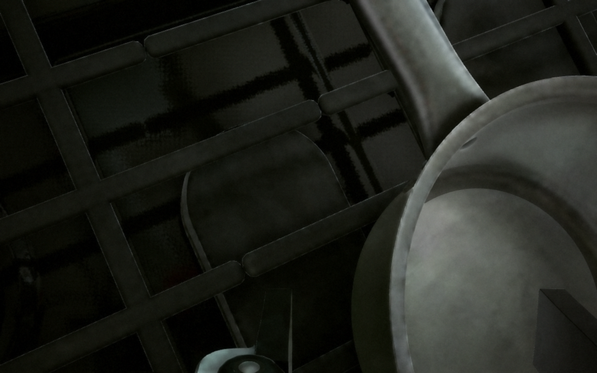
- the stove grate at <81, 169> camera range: 0.243 m
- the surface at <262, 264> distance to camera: 0.252 m
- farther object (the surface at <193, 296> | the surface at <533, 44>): The surface at <533, 44>
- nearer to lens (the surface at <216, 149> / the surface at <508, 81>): The surface at <216, 149>
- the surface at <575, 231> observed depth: 0.283 m
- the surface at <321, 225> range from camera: 0.261 m
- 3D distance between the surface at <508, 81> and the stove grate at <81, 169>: 0.228 m
